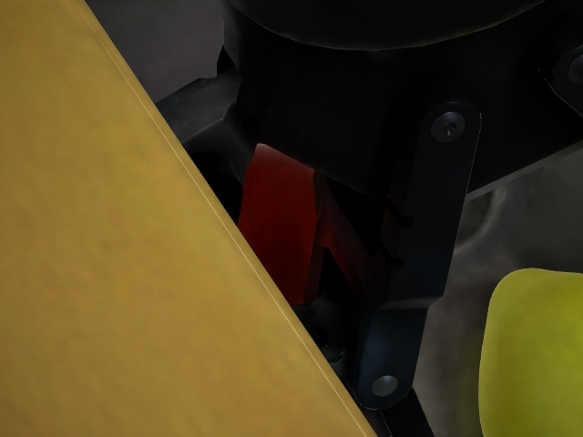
Operator: Depth of the spot at pixel <558, 167> from the viewer?
[A] 20.1 inches [B] 5.4 inches [C] 10.4 inches
Robot: A
Operator: i need the depth for the spot at pixel <238, 59>
[A] 7.9 inches [B] 4.0 inches [C] 15.6 inches
Robot: C
Operator: the spot at pixel <516, 23> or the spot at pixel <70, 359> nearer to camera
[A] the spot at pixel <70, 359> [B] the spot at pixel <516, 23>
Robot: A
